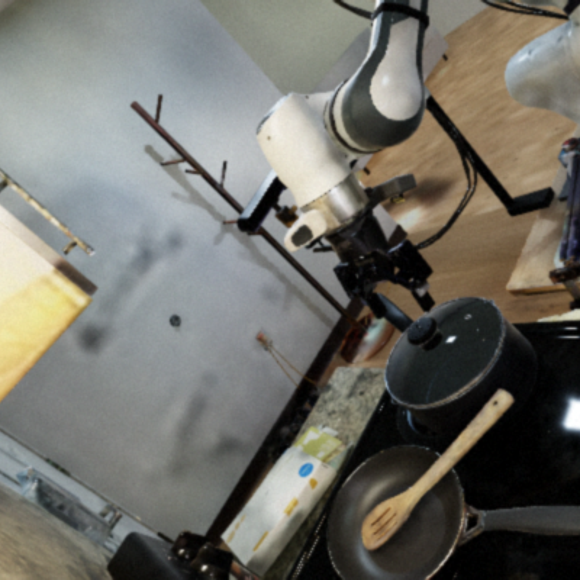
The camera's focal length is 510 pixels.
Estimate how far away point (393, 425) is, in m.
0.909
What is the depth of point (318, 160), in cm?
66.1
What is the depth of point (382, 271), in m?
0.708
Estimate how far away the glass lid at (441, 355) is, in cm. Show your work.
True size ≈ 20.3 cm
Endpoints: (397, 400), (494, 303)
Size in the image = √((494 - 397)² + (400 - 303)²) = 137 px
Depth = focal length × true size / size in the image = 510 × 20.3 / 137 = 75.6 cm
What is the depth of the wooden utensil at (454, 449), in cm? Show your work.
True size ≈ 30.1 cm
Endpoints: (362, 542), (510, 394)
Size in the image = √((510 - 362)² + (542 - 394)²) = 209 px
Depth = focal length × true size / size in the image = 510 × 30.1 / 209 = 73.4 cm
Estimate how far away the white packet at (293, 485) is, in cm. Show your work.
True size ≈ 30.6 cm
Endpoints: (239, 559), (335, 430)
Size in the image = √((335 - 239)² + (559 - 430)²) = 161 px
Depth = focal length × true size / size in the image = 510 × 30.6 / 161 = 96.9 cm
